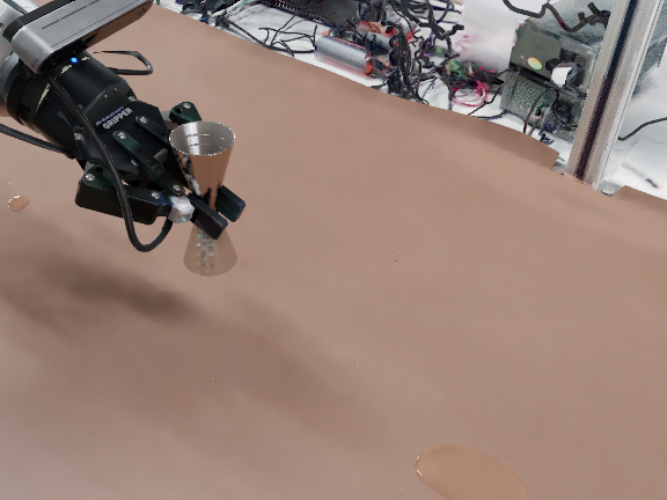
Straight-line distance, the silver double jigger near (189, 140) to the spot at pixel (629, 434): 42 cm.
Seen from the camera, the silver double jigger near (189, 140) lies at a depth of 57 cm.
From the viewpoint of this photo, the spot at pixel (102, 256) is 73 cm away.
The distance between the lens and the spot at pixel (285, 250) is 75 cm.
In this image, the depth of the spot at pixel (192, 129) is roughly 57 cm.
